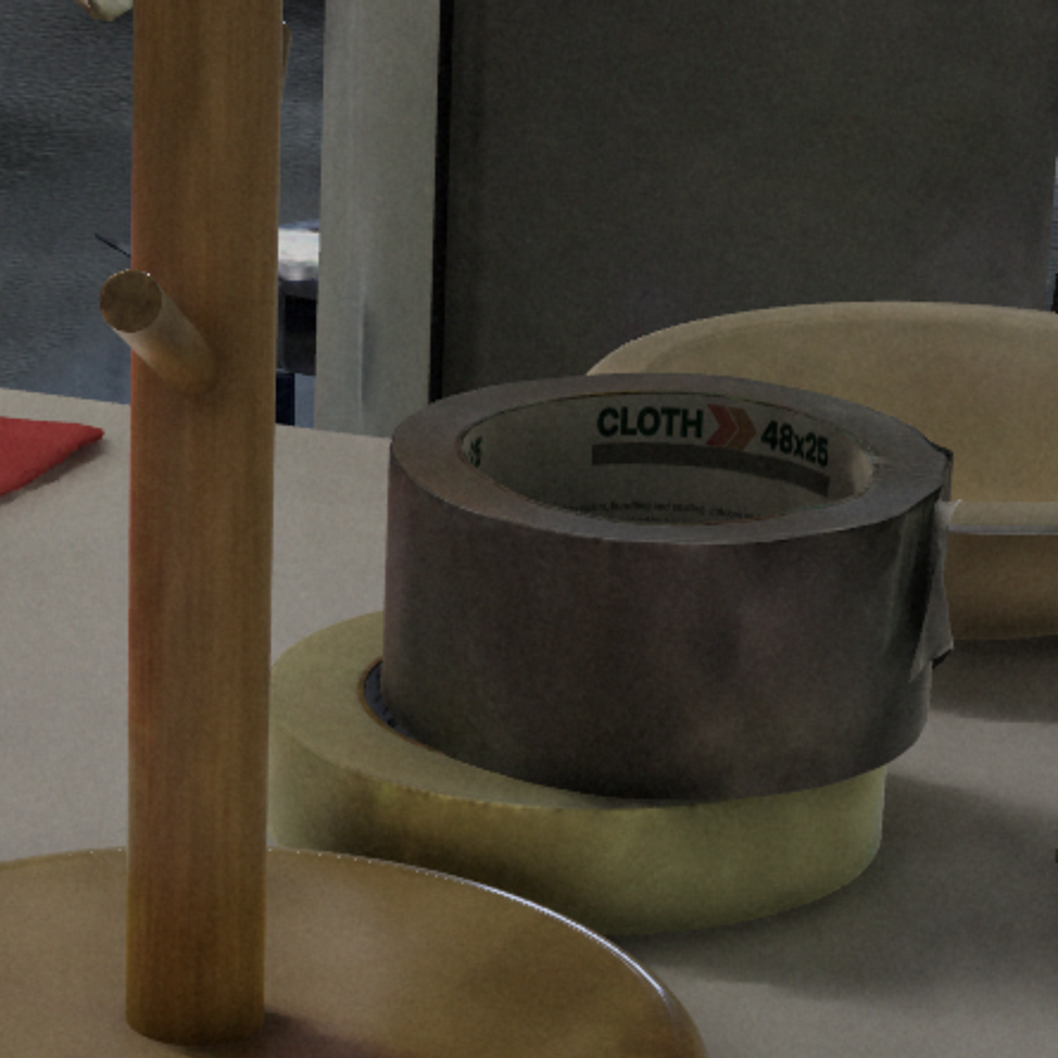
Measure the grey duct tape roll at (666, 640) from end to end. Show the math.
Real span ≈ 10.2 cm
Endpoints: (385, 576), (946, 595)
Apparent span = √((946 − 385)² + (595 − 576)²) = 561 px
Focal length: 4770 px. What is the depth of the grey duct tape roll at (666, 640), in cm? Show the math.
Distance = focal length × real span / apparent span = 4770 × 10.2 / 561 = 86.7 cm
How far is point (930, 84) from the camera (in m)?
1.78
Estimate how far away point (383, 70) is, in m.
1.77
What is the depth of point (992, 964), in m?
0.84
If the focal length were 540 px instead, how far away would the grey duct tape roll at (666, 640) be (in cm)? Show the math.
Distance = focal length × real span / apparent span = 540 × 10.2 / 561 = 9.8 cm
